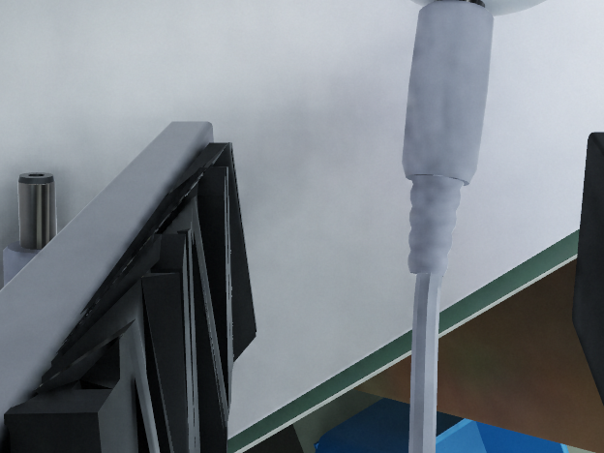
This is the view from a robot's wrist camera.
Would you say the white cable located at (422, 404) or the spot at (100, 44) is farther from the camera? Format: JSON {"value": "spot at (100, 44)"}
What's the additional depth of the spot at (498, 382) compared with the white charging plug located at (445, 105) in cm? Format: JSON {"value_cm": 62.5}
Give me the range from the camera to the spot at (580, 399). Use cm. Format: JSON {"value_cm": 66.8}
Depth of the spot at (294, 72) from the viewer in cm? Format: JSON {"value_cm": 18.0}
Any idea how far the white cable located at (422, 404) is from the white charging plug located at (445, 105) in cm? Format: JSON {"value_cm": 3.9}
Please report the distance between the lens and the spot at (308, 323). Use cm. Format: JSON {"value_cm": 18.1}
